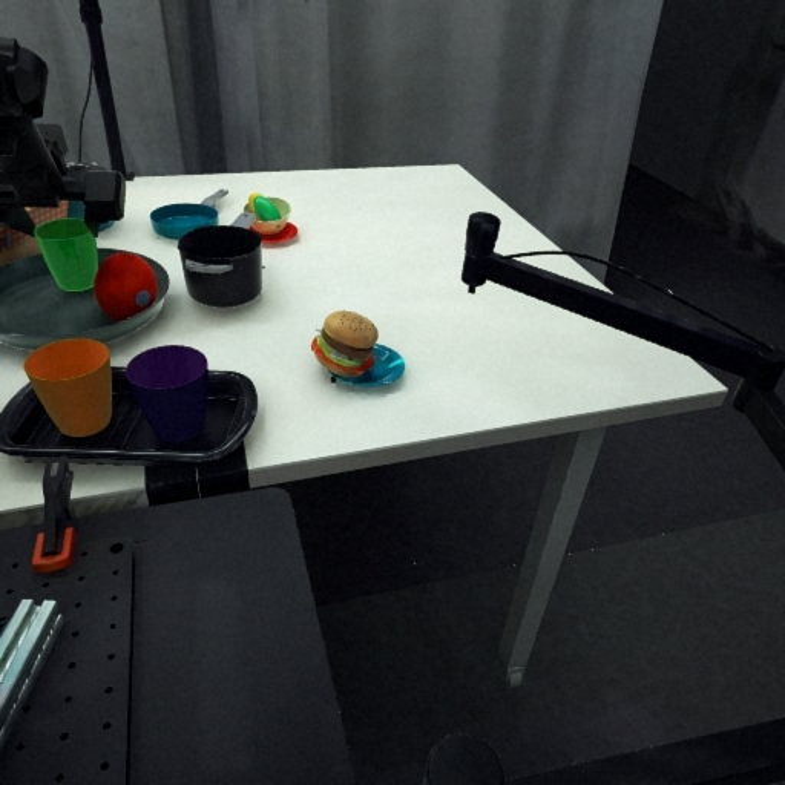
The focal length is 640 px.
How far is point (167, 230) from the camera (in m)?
1.065
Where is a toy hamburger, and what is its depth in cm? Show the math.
Position in the image: (339, 336)
Edges: (335, 373), (357, 314)
Size in pixels = √((357 − 335)² + (373 − 314)²) = 63 px
Actual size ≈ 7.5 cm
Depth = focal length × actual size ÷ size in pixels = 640 × 7.5 ÷ 63 = 76.2 cm
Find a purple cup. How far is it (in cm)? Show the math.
Position in the image: (172, 402)
Edges: (167, 345), (167, 441)
Size in pixels = 441 − 345 = 96 px
Actual size ≈ 10.1 cm
Depth = focal length × actual size ÷ size in pixels = 640 × 10.1 ÷ 96 = 67.3 cm
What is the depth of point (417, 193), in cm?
133.5
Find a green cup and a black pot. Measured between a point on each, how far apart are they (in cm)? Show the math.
Green cup: at (68, 255), depth ≈ 84.9 cm
Black pot: at (207, 269), depth ≈ 84.4 cm
Difference in the image plane ≈ 18.7 cm
Depth difference = 84.9 − 84.4 = 0.5 cm
Distance = √(difference in the image plane² + depth difference²) = √(18.7² + 0.5²) = 18.7 cm
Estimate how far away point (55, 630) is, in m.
0.463
